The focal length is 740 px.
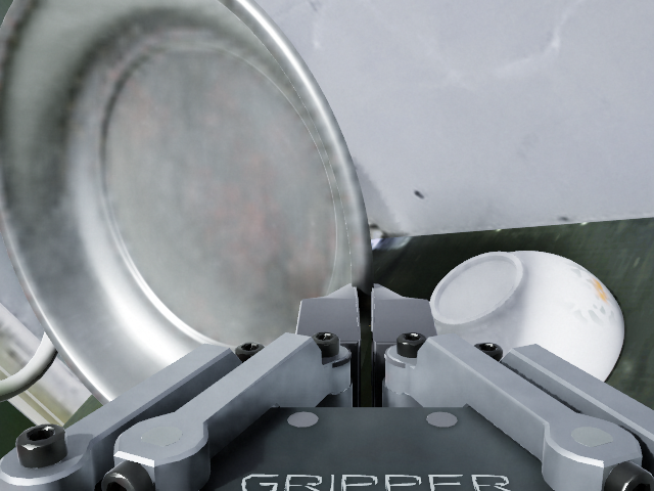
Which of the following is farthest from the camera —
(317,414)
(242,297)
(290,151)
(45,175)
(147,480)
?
(45,175)

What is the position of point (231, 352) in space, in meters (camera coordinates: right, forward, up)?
(-0.015, 0.115, -0.017)

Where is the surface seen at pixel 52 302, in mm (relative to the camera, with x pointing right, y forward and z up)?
(-104, 282, -21)

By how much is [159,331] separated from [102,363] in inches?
0.93

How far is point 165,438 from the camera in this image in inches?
3.52

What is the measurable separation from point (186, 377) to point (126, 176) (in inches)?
7.13

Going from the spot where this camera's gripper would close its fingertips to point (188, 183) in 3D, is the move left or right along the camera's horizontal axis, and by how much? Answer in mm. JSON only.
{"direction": "left", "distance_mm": 57}

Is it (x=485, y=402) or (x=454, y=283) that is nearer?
(x=485, y=402)

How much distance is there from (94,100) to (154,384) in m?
0.187

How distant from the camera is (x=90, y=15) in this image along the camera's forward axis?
23.9cm

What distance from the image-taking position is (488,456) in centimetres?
9.6

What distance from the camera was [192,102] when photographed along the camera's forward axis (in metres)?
0.242

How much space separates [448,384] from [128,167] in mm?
188

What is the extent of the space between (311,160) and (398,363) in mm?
106

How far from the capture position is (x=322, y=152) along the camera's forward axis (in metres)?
0.214

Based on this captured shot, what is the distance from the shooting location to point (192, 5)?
0.723ft

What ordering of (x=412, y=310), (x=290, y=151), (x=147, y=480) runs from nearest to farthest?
(x=147, y=480) → (x=412, y=310) → (x=290, y=151)

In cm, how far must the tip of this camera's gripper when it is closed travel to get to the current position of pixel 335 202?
3.0

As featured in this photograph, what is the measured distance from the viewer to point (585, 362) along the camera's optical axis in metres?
0.256

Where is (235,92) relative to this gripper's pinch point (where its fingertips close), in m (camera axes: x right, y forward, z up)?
(-0.038, 0.029, 0.059)

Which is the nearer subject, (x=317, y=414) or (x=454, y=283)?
(x=317, y=414)

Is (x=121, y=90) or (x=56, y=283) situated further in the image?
(x=56, y=283)

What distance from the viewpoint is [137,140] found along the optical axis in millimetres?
263

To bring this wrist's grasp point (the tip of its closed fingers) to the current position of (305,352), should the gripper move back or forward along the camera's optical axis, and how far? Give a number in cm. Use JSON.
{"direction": "back", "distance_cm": 8.4}

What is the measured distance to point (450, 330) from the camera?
0.274 metres

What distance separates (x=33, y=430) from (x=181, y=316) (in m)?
0.194

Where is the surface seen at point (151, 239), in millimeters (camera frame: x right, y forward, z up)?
(-65, 275, 2)
